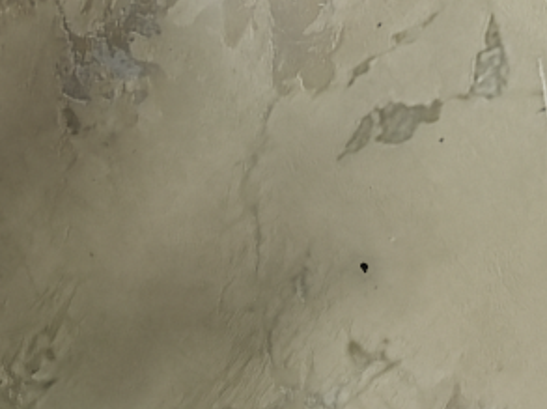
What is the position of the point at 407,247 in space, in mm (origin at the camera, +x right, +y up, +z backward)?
(51, -16, -207)

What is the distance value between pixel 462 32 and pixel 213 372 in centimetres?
16.8

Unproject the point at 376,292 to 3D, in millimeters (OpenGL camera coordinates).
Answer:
(40, -34, -214)

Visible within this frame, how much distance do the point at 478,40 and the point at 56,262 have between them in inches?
7.81

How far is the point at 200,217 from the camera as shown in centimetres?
23.9

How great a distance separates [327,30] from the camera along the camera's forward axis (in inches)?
8.25

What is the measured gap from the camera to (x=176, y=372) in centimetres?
25.3

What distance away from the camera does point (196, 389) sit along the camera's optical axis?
0.250 meters

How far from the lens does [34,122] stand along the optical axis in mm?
263

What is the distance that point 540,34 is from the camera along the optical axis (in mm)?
180

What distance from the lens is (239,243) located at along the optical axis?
0.234 m

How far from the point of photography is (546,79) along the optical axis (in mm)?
181

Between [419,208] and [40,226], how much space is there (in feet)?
0.540

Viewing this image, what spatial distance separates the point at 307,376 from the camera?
229mm

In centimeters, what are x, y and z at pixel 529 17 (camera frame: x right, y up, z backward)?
(8.7, 6.4, -18.1)
